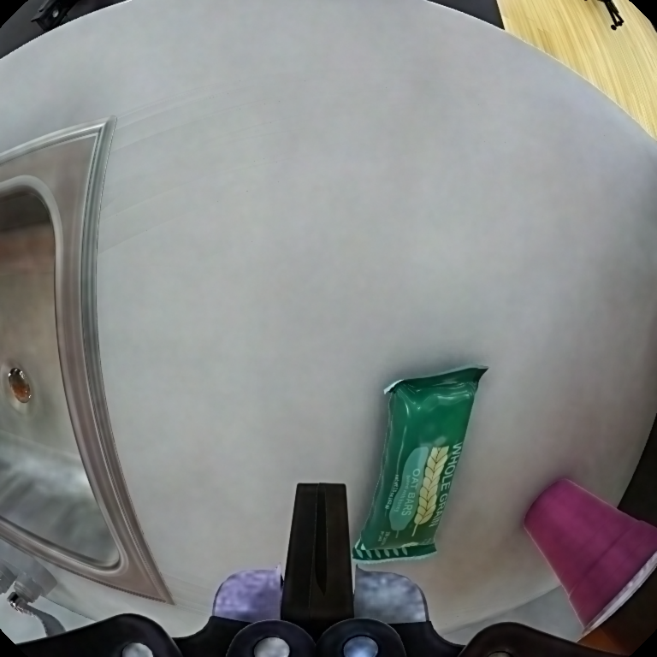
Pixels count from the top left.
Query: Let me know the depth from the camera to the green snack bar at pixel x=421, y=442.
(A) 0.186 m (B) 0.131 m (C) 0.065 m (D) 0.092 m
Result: B
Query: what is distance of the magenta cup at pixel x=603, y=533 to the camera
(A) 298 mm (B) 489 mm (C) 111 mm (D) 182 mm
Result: C
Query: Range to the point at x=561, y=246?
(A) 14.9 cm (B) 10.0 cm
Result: A
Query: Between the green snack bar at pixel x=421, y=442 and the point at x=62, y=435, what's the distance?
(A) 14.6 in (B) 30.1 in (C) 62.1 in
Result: A
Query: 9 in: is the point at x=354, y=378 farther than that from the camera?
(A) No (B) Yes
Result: A
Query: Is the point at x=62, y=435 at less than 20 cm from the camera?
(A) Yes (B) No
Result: B
